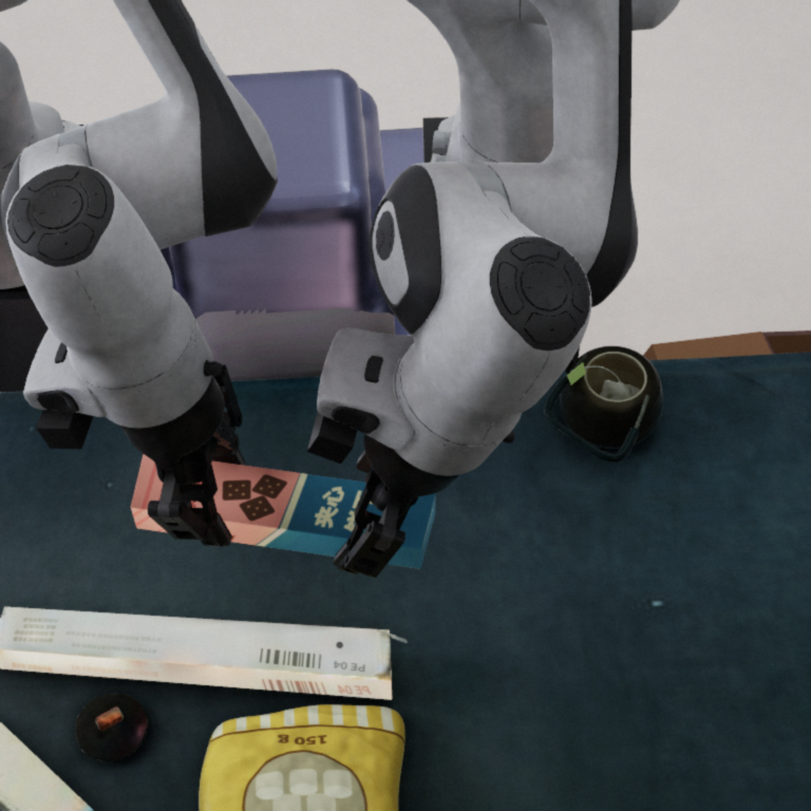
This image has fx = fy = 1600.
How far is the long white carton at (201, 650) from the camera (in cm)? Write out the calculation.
Real size ≈ 5.4 cm
Opposite edges: (199, 684), (204, 618)
Size in pixels = √((204 − 199)² + (684 − 618)²) = 66 px
Depth = focal length × real size ÷ size in pixels = 1600 × 5.4 ÷ 66 = 130.9 cm
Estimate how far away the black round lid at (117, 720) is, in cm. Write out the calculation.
Real size ≈ 5.8 cm
Opposite edges: (85, 752), (137, 701)
Size in pixels = √((137 − 85)² + (752 − 701)²) = 73 px
Depth = focal length × real size ÷ size in pixels = 1600 × 5.8 ÷ 73 = 127.1 cm
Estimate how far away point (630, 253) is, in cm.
107.4
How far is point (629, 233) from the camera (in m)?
1.07
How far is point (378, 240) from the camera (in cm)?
105.5
